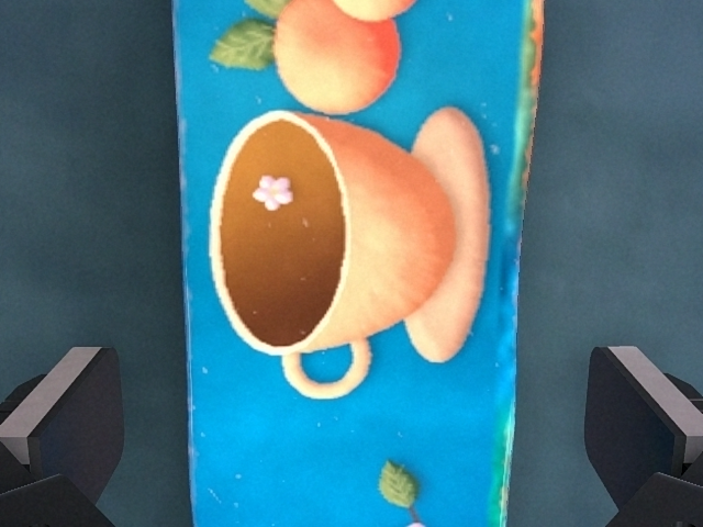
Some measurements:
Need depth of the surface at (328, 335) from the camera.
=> About 12.4 centimetres from the camera.
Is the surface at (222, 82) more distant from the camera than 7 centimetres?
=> yes
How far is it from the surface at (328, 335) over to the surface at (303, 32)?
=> Straight line: 4.6 centimetres.
